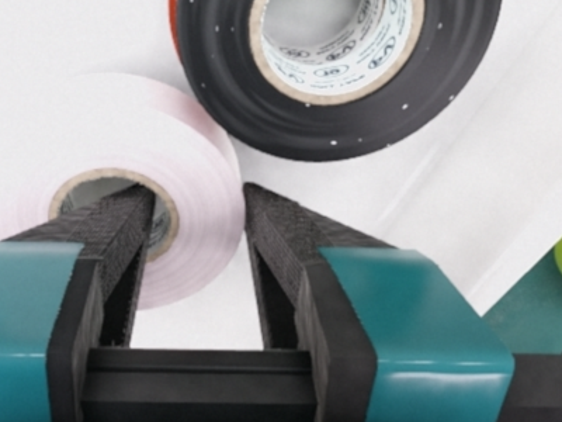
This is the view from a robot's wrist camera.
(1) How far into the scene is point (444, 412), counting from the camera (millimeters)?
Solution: approx. 82 mm
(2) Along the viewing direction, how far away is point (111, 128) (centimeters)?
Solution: approx. 12.7 cm
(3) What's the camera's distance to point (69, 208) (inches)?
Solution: approx. 6.1 in
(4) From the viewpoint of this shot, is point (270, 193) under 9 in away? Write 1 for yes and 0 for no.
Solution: 1
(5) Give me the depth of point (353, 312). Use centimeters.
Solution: approx. 8.5 cm
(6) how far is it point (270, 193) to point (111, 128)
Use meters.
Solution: approx. 0.048 m
